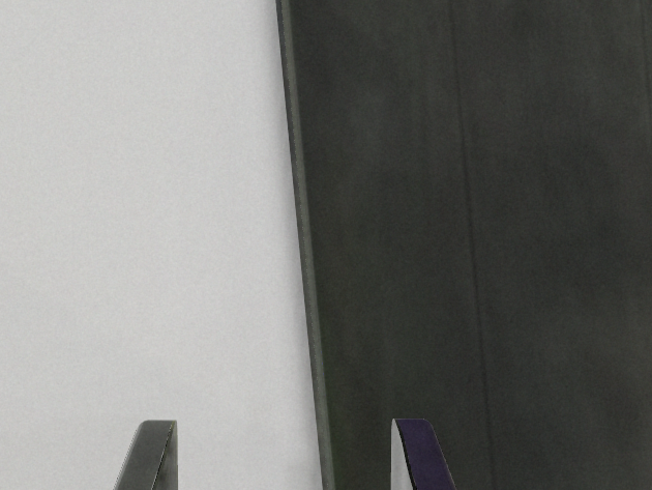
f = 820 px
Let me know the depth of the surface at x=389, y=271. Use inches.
Roughly 11.2 inches.

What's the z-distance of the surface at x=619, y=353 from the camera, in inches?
It's 13.5 inches away.

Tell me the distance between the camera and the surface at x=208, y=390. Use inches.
About 10.7 inches.

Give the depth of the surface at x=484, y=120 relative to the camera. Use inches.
Roughly 11.8 inches from the viewpoint.

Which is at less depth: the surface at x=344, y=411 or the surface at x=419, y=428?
The surface at x=419, y=428 is closer.

